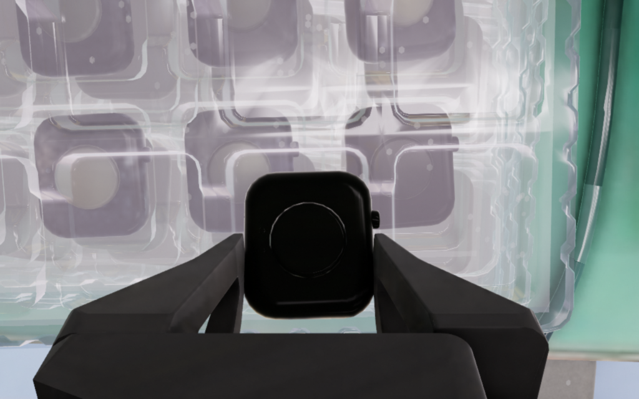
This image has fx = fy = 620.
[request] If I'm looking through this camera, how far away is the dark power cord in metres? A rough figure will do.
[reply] 0.29 metres
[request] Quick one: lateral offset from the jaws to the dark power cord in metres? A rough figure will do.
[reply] 0.13 metres right
